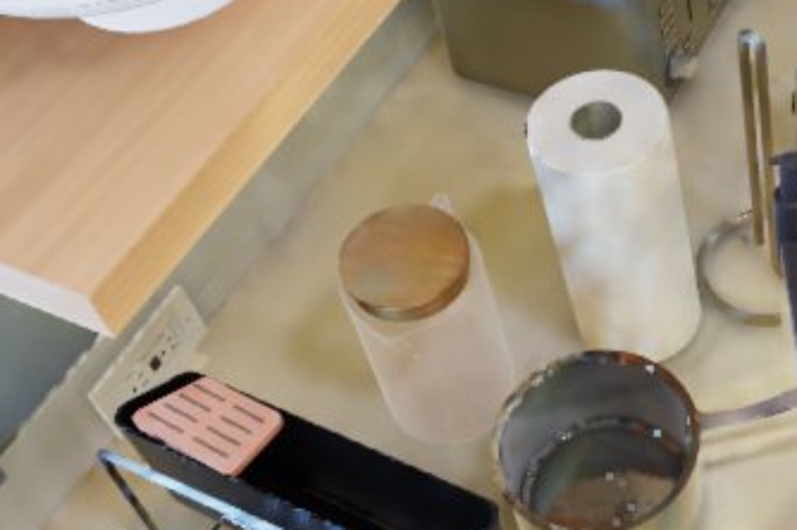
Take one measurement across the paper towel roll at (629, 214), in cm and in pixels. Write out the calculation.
True span ~ 11.2 cm
Edge pixels: (553, 233), (682, 201)
Span in the image = sqrt((682 - 553)**2 + (233 - 201)**2) = 133 px
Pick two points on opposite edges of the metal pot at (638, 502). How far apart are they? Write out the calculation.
True span ~ 17.3 cm
Edge pixels: (542, 365), (701, 500)
Span in the image = sqrt((701 - 542)**2 + (500 - 365)**2) = 209 px
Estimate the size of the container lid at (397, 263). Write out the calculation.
True span ~ 10.9 cm
Edge pixels: (339, 263), (469, 263)
Span in the image = 469 - 339 = 130 px
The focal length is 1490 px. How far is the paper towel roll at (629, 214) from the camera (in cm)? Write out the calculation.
Distance = focal length * true span / span in the image = 1490 * 11.2 / 133 = 125.5 cm
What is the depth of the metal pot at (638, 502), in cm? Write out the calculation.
Distance = focal length * true span / span in the image = 1490 * 17.3 / 209 = 123.3 cm
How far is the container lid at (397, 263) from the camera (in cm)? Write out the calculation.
Distance = focal length * true span / span in the image = 1490 * 10.9 / 130 = 124.9 cm
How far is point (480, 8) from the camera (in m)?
1.537
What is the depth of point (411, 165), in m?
1.571
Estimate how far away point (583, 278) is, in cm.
128.6
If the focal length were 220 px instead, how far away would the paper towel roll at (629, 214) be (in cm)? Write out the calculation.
Distance = focal length * true span / span in the image = 220 * 11.2 / 133 = 18.5 cm
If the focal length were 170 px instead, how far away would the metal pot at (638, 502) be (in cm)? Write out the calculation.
Distance = focal length * true span / span in the image = 170 * 17.3 / 209 = 14.1 cm
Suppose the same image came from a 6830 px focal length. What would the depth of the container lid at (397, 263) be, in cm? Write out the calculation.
Distance = focal length * true span / span in the image = 6830 * 10.9 / 130 = 572.7 cm
